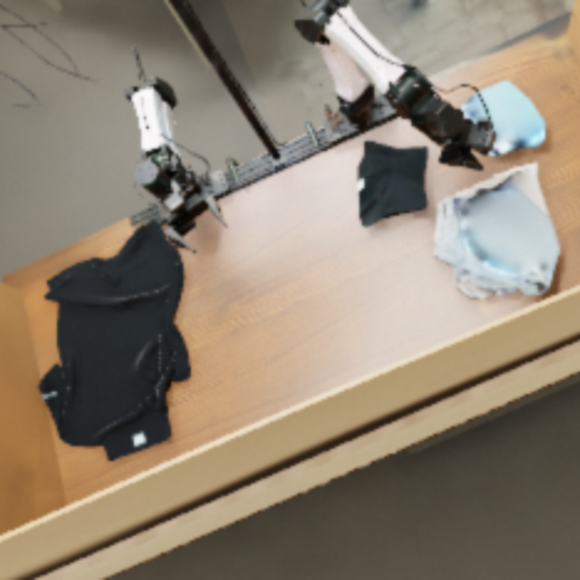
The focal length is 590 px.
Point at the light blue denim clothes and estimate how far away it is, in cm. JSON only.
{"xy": [477, 229], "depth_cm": 137.7}
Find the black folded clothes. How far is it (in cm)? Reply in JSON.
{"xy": [390, 174], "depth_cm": 149.9}
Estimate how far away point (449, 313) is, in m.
1.404
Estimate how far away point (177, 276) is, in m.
1.553
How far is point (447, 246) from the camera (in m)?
1.395
